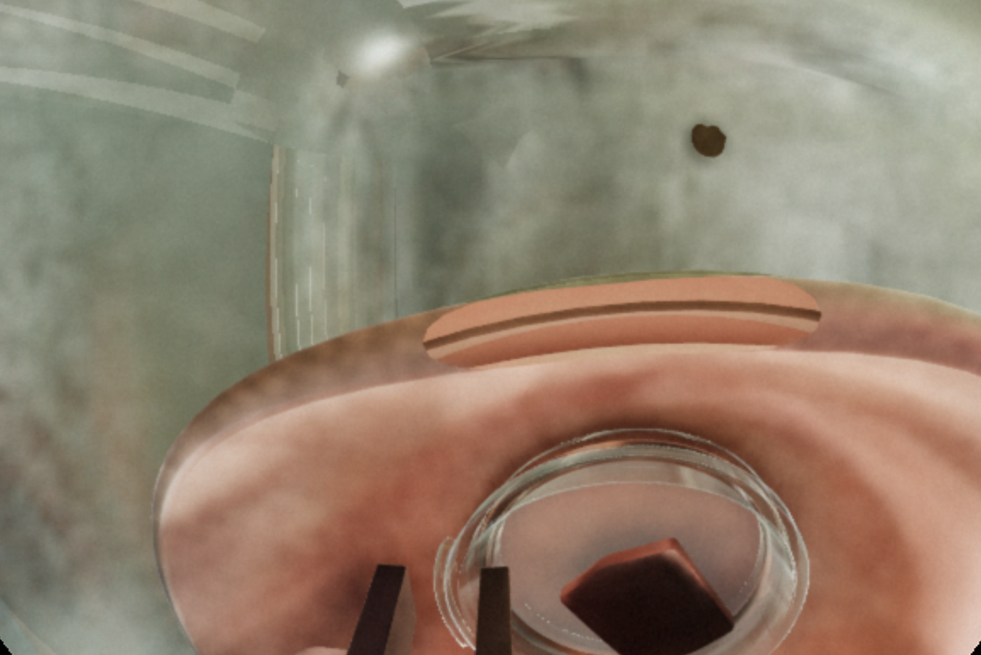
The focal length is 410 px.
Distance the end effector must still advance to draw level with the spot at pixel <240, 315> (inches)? approx. 0.7 inches
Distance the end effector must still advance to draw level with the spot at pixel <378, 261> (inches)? approx. 1.8 inches
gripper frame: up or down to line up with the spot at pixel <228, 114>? up
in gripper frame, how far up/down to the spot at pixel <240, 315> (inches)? up: 2.6 inches
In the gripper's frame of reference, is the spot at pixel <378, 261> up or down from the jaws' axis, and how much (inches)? up: 3.1 inches
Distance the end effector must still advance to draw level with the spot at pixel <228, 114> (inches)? approx. 0.4 inches
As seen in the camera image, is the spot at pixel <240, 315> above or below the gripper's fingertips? above
